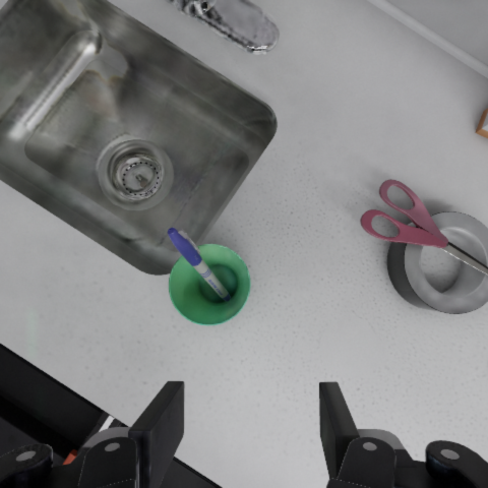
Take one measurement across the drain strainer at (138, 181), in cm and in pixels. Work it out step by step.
Actual size ≈ 7.5 cm
Edge pixels: (138, 155), (138, 198)
Size in the image = 198 - 155 = 43 px
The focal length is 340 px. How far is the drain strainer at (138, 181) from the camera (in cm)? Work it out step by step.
Distance from the camera = focal length * actual size / size in the image = 340 * 7.5 / 43 = 59.3 cm
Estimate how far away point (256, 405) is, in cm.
39.3
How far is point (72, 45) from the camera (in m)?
0.537
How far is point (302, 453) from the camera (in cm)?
39.1
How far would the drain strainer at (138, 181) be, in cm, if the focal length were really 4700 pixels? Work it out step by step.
Distance from the camera = focal length * actual size / size in the image = 4700 * 7.5 / 43 = 819.8 cm
